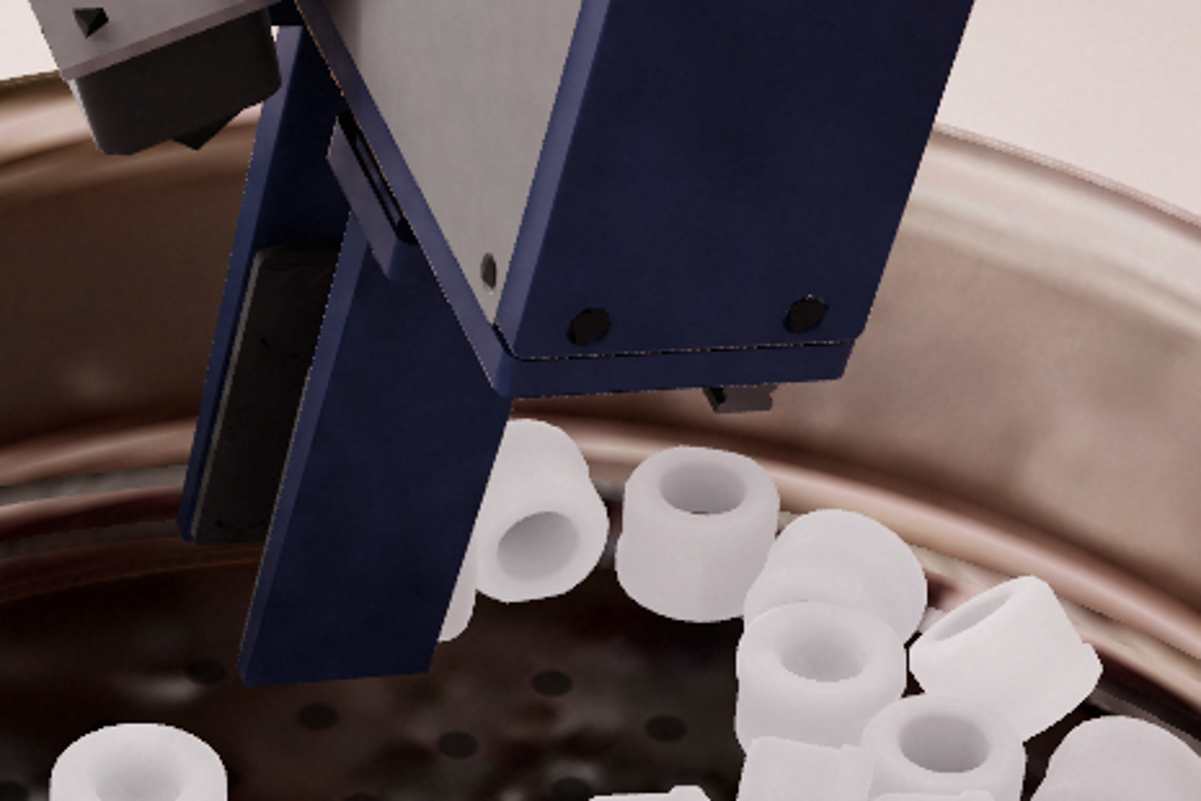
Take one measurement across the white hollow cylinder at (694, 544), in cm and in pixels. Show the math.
Real span ≈ 2.6 cm
Endpoints: (684, 619), (709, 449)
Span in the image = √((709 − 684)² + (619 − 449)²) = 172 px
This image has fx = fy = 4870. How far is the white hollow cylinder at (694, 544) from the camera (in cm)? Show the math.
Distance = focal length × real span ÷ span in the image = 4870 × 2.6 ÷ 172 = 73.6 cm
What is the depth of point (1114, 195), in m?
0.68
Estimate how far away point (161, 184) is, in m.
0.70
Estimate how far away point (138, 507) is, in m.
0.72
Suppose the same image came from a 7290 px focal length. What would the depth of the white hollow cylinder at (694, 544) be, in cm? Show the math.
Distance = focal length × real span ÷ span in the image = 7290 × 2.6 ÷ 172 = 110.2 cm
